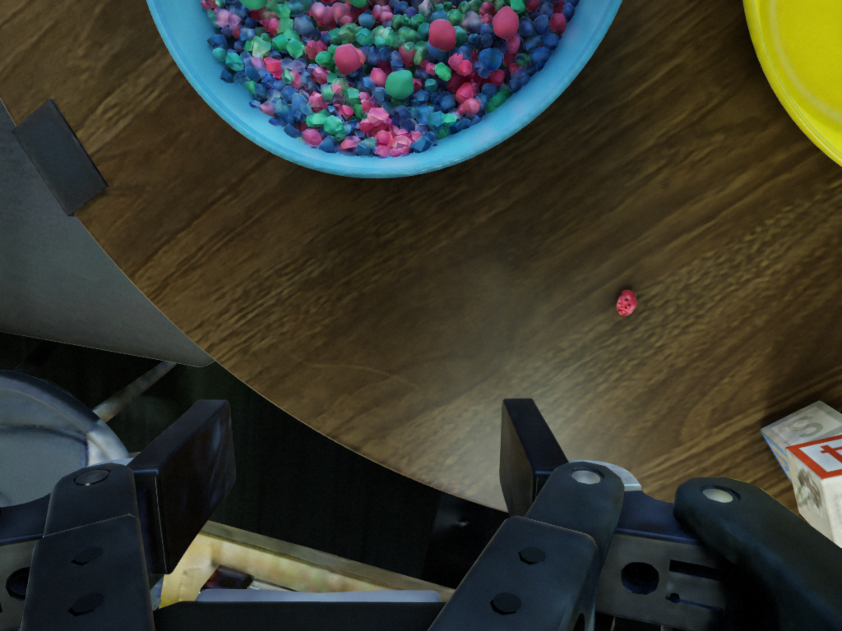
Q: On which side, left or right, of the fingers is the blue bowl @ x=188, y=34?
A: left
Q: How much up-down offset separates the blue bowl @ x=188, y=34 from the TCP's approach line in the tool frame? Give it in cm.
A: up 11.6 centimeters
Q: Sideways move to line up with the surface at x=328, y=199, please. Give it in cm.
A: left 3.1 centimeters
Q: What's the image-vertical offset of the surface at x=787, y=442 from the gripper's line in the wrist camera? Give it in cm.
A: down 4.6 centimeters
